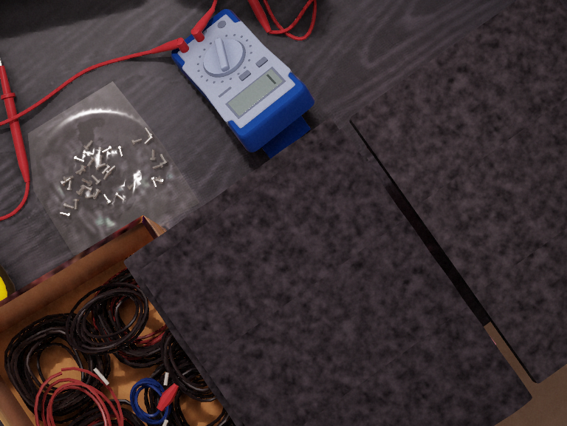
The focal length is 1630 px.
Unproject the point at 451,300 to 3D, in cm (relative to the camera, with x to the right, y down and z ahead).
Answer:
(12.8, 6.7, 124.2)

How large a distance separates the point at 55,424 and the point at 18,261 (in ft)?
0.48

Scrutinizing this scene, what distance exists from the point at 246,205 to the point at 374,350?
0.15 m

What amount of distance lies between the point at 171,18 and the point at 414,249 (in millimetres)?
335

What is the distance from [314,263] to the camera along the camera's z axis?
1.24 meters

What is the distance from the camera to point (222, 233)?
1.24m

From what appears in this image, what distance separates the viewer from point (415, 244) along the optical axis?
1.24 m

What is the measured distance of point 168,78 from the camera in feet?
4.68

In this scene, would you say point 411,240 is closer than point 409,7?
Yes

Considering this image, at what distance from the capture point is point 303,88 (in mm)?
1326

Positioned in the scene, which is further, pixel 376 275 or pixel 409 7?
pixel 409 7

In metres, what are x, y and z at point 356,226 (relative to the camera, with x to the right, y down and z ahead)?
(0.056, 0.010, 1.244)

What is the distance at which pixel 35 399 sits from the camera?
1.33 meters

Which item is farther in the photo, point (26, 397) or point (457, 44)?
point (26, 397)

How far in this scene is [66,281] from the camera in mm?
1348

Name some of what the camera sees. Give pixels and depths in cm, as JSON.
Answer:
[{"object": "black foam sheet", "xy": [288, 320], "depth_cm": 123.9}, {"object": "red cables", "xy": [63, 386], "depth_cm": 133.1}, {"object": "test lead plug", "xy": [169, 44], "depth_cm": 139.3}, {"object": "red connector", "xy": [169, 396], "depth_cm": 133.0}, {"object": "test lead probe", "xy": [21, 154], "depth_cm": 141.1}]

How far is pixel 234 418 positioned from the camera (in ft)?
4.13

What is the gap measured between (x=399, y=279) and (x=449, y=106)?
139mm
